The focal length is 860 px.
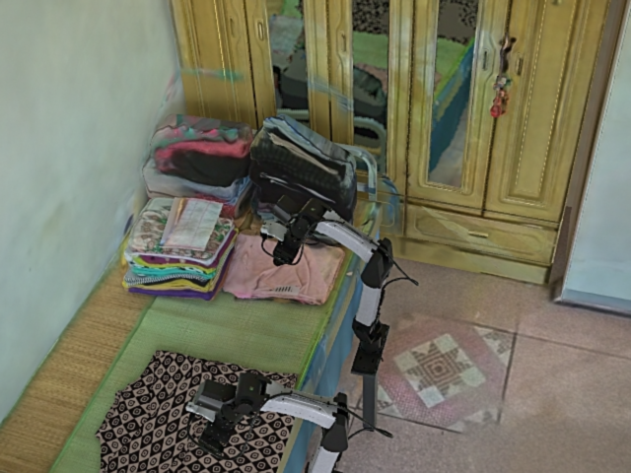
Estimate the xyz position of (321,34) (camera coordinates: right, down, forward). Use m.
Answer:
(0.022, -0.707, 2.999)

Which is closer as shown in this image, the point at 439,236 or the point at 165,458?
the point at 165,458

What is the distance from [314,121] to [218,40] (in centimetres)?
46.7

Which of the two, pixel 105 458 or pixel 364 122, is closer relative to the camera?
pixel 105 458

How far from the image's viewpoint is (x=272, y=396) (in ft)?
6.52

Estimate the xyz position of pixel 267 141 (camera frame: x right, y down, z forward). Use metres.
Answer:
(-0.172, -0.342, 3.078)

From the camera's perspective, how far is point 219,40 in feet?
10.32

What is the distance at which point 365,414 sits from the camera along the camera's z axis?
2.98 meters

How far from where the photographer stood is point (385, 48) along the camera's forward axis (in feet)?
9.70

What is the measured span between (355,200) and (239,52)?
0.70m

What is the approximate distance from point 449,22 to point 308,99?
2.112 feet

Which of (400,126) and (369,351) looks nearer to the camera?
(369,351)

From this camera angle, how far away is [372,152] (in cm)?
329.4

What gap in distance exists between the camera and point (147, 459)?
2.50 meters

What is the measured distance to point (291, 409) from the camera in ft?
6.62

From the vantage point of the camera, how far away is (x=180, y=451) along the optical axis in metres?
2.51

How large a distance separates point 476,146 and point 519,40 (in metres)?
0.47
